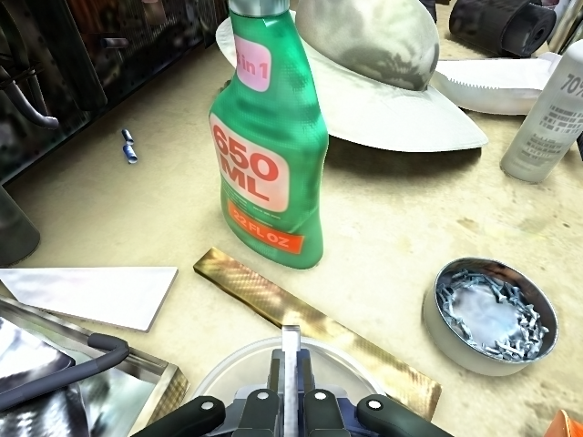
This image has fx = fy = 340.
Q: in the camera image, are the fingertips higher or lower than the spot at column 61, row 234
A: lower
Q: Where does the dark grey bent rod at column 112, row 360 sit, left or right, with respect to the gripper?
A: left
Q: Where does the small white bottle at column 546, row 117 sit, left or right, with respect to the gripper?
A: right
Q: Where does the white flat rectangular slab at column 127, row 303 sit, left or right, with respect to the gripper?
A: left
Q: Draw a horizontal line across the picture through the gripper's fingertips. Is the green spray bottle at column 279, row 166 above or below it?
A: above
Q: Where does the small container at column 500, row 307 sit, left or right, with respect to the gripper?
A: right
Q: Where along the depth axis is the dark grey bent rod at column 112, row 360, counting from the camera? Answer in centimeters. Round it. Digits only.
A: 20
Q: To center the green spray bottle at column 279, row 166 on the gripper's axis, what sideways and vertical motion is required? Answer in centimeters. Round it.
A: 1 to the left, then 10 up
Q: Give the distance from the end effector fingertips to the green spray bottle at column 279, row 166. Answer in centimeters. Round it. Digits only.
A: 13
